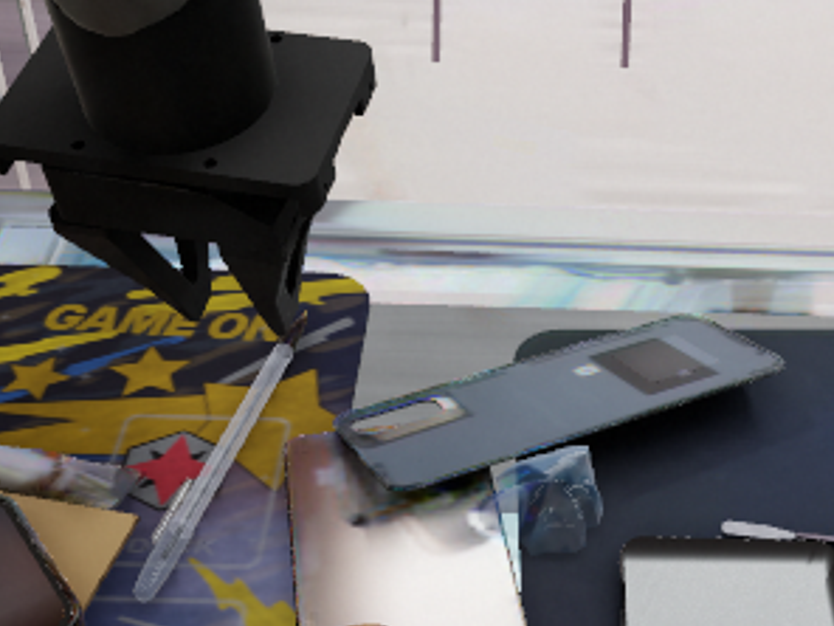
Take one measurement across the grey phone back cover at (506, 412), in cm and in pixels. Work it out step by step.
True size: about 16.0 cm
Endpoints: (360, 456), (752, 341)
Apparent size = sqrt((752 - 360)^2 + (456 - 341)^2) = 409 px
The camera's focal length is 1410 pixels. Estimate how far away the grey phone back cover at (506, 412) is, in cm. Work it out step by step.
Distance = focal length * true size / apparent size = 1410 * 16.0 / 409 = 55.2 cm
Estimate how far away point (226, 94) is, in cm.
39.4
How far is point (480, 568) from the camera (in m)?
0.473
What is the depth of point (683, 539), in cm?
47.7
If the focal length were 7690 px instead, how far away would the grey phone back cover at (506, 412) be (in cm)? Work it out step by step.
Distance = focal length * true size / apparent size = 7690 * 16.0 / 409 = 300.8 cm
